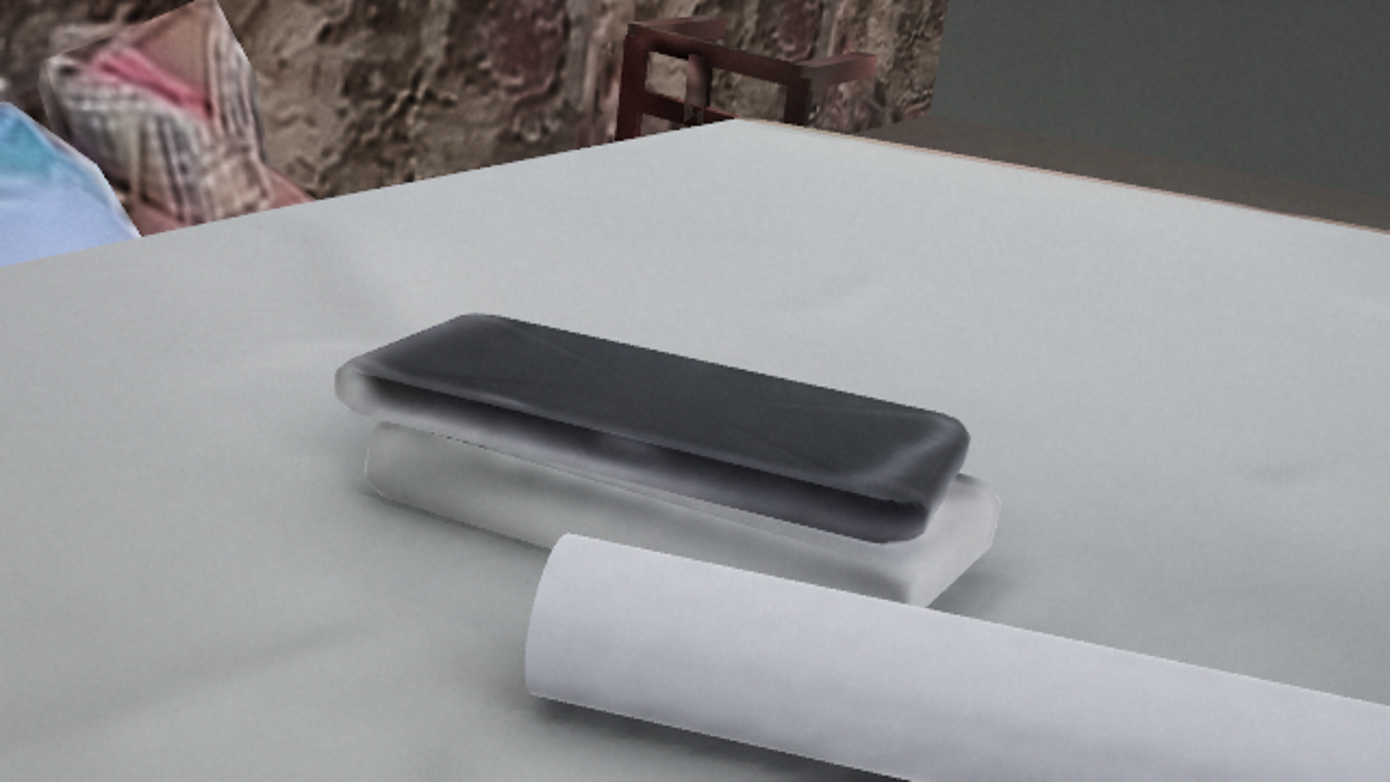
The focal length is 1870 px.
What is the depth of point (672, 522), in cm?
44.4
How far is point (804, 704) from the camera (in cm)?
35.7
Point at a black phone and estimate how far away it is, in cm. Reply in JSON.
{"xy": [470, 368], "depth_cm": 49.1}
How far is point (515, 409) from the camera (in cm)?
46.2
